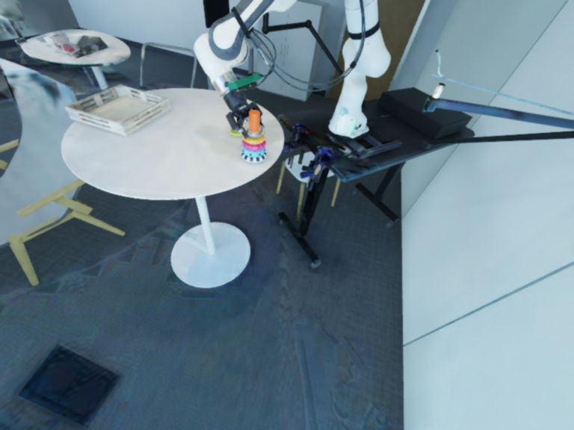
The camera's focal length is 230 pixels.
Query: Quick one: depth of the point at (x=78, y=214)? Report lengths in mm. Number only.
Result: 1546
Query: Quick one: depth of the wooden tray box at (x=129, y=114)? Report lengths in mm. Number only.
Result: 1083
Query: Quick one: depth of the point at (x=243, y=1)? Report lengths in mm. Number only.
Result: 661
Query: Quick one: depth of the point at (x=137, y=163)? Report lengths in mm. Number only.
Result: 871
